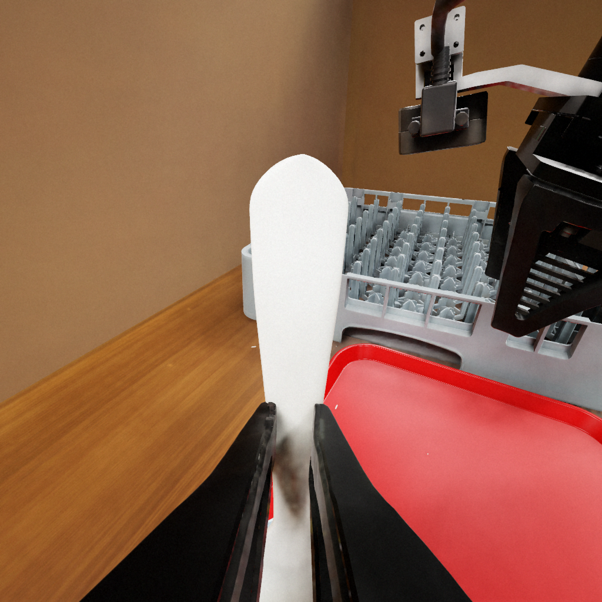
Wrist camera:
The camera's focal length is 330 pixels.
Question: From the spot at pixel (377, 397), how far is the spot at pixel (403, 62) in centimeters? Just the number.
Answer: 84.9

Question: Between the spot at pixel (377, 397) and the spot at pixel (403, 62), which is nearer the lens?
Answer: spot at pixel (377, 397)

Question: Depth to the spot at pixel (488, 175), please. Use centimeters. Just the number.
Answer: 82.8

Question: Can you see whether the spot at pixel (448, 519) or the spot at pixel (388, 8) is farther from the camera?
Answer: spot at pixel (388, 8)

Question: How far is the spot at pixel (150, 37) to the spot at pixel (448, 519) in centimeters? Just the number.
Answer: 61.1

